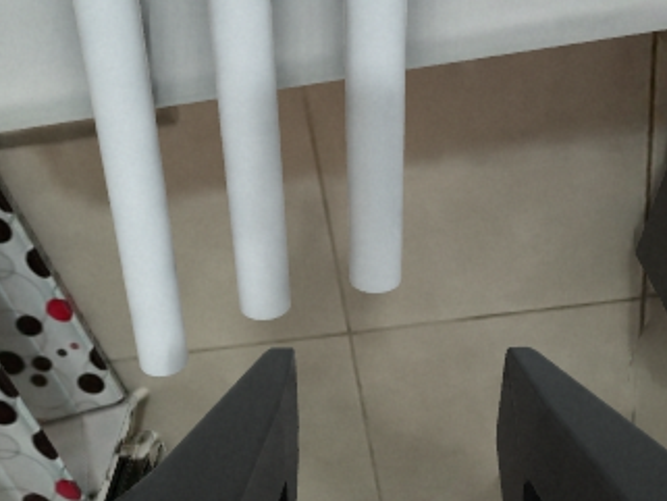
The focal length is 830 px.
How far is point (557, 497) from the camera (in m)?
0.070
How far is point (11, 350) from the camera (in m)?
1.067
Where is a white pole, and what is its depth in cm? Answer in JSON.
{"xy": [156, 314], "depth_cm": 17.0}
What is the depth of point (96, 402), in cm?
111.7
